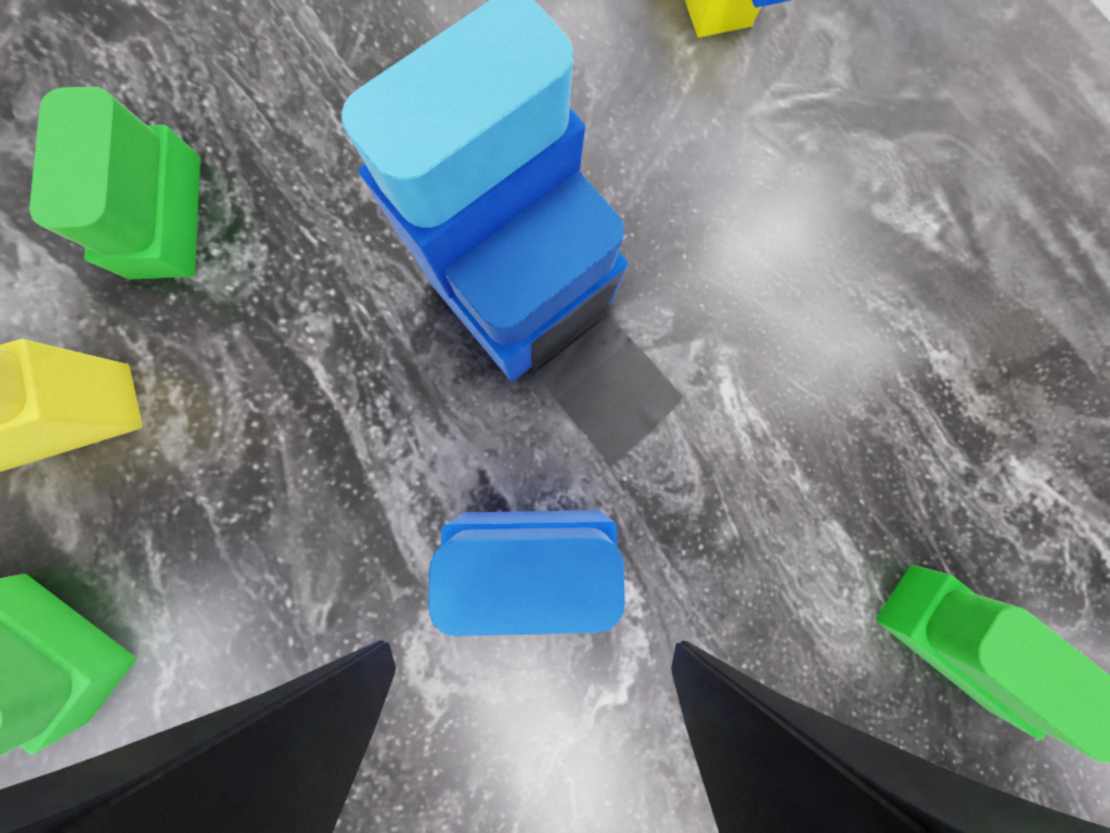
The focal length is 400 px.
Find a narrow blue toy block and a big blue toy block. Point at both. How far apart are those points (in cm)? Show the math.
Narrow blue toy block: pixel (523, 567), depth ~ 12.2 cm
Big blue toy block: pixel (566, 283), depth ~ 13.4 cm
Difference in the image plane ~ 9.2 cm
Depth difference = 13.4 - 12.2 = 1.2 cm
Distance = sqrt(difference in the image plane**2 + depth difference**2) = sqrt(9.2**2 + 1.2**2) = 9.3 cm
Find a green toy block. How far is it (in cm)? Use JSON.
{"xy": [1010, 667], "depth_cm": 14.2}
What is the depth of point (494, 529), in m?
0.142
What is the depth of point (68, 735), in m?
0.166
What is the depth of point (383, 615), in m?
0.174
